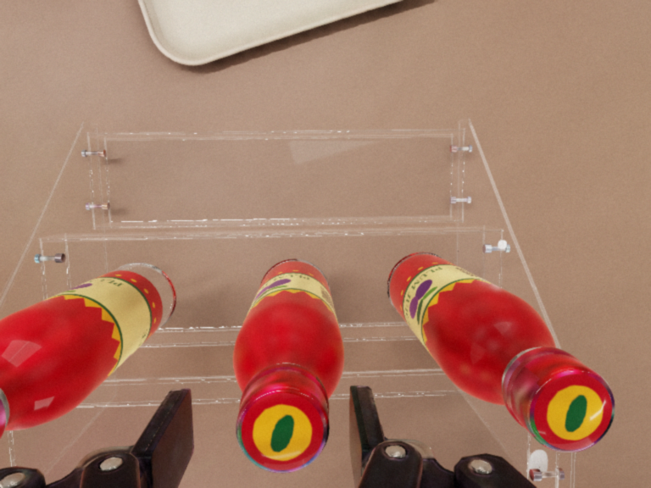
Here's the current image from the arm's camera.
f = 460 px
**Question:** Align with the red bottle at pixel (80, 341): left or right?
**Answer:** left

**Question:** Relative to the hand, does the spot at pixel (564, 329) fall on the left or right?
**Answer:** right

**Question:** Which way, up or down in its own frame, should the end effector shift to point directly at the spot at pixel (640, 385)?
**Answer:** down

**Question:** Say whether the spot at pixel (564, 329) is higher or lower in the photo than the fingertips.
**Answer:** higher

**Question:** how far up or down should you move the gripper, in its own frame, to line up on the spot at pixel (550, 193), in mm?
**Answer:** 70 millimetres up

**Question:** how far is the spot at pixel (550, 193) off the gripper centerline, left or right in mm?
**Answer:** 226 millimetres right

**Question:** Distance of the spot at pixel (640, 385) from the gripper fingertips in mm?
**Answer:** 419 millimetres

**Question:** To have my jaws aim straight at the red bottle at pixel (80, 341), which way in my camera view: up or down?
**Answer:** up

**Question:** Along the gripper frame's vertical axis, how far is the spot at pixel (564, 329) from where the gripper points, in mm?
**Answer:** 52 millimetres down

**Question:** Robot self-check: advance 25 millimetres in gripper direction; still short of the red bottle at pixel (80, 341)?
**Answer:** yep

